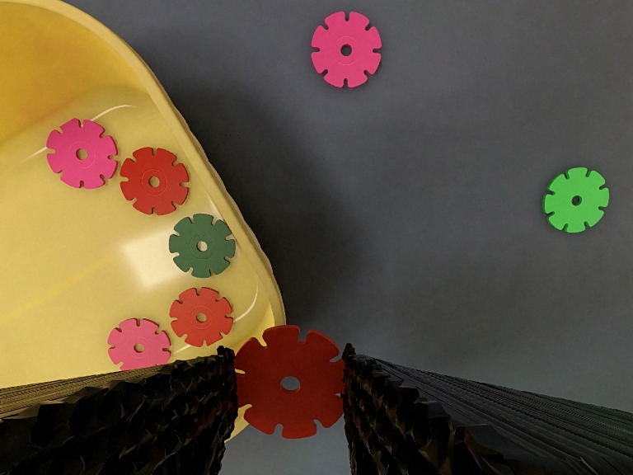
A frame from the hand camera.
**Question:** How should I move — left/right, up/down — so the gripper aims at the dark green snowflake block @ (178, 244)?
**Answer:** Left by 63 millimetres, up by 27 millimetres

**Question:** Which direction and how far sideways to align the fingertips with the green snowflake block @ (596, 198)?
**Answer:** Right by 151 millimetres

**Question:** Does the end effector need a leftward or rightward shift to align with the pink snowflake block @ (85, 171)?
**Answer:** Left

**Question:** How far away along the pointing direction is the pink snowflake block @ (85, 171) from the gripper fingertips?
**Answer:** Roughly 75 millimetres

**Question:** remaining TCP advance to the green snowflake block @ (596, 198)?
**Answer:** Roughly 84 millimetres

